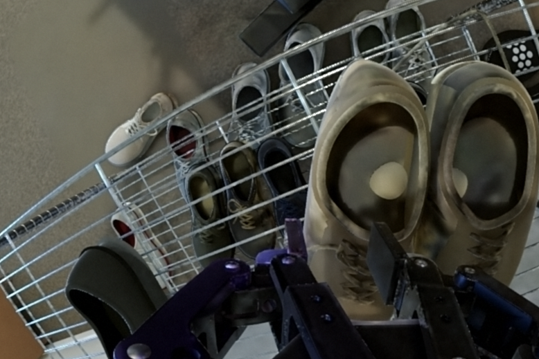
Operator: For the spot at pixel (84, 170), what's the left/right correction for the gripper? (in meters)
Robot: left 0.249 meters
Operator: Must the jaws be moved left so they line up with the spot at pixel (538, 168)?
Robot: no
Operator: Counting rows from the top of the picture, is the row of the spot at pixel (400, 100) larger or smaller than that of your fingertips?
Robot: smaller
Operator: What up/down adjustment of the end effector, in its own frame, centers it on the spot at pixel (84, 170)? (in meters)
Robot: down 0.015 meters
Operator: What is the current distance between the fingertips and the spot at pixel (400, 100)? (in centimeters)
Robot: 10.7 centimeters
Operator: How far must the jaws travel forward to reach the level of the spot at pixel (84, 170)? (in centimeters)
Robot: 23.5 centimeters
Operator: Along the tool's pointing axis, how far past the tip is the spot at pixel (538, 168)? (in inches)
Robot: 2.8 inches
